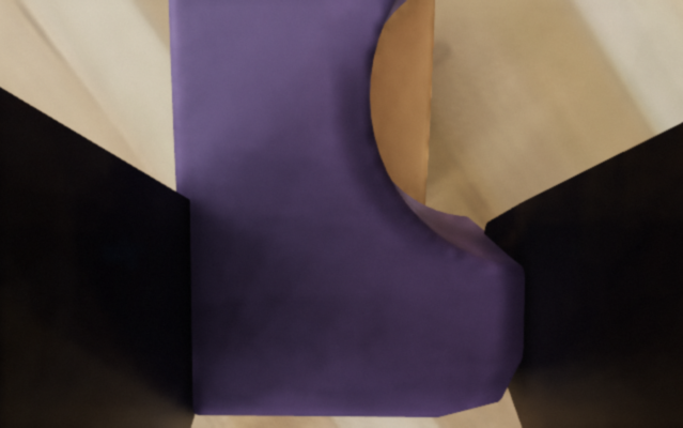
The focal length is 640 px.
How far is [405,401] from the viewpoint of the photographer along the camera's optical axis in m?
0.08

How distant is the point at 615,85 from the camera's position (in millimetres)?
189

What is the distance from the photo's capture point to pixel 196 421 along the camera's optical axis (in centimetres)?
20.5

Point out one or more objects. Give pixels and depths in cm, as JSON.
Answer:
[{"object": "purple block", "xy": [253, 146], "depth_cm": 7.1}]

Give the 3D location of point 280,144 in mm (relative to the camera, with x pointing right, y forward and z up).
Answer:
(-7, 71, 8)

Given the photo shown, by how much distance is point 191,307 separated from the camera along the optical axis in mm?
74

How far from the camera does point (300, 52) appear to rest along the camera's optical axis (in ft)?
0.23

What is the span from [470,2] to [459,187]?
5.4 centimetres

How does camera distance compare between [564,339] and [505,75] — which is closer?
[564,339]

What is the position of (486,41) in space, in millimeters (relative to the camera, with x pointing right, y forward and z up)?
(43, 188, 51)

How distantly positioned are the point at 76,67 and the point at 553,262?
167mm

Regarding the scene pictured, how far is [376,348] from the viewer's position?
7.5 cm

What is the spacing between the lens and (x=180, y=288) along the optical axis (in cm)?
7.0

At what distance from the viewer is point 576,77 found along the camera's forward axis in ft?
0.62

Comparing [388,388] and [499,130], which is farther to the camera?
[499,130]

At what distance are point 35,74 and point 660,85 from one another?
185 millimetres

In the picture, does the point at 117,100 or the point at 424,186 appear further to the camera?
the point at 117,100
